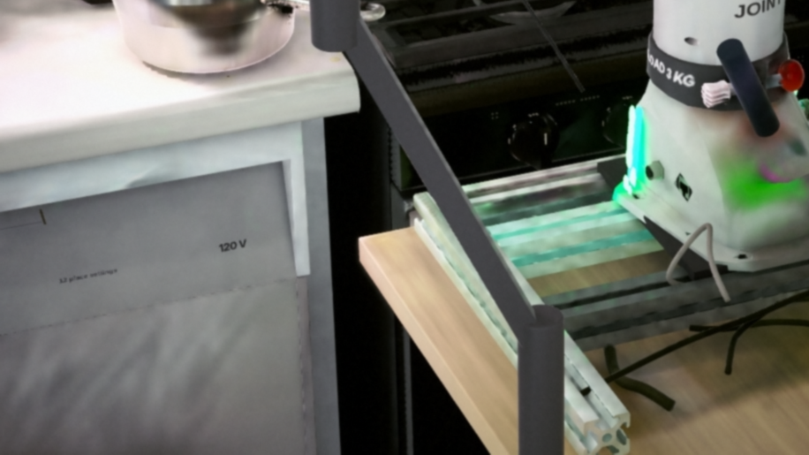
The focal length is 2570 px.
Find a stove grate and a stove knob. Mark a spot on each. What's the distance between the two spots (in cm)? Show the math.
Stove grate: at (393, 49), depth ≈ 238.2 cm
Stove knob: at (536, 143), depth ≈ 242.0 cm
Difference across the image ≈ 16.0 cm
Depth difference = 242.0 - 238.2 = 3.8 cm
Total distance = √(difference across the image² + depth difference²) = √(16.0² + 3.8²) = 16.4 cm
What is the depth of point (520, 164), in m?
2.464
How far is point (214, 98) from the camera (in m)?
2.383
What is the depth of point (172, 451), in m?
2.557
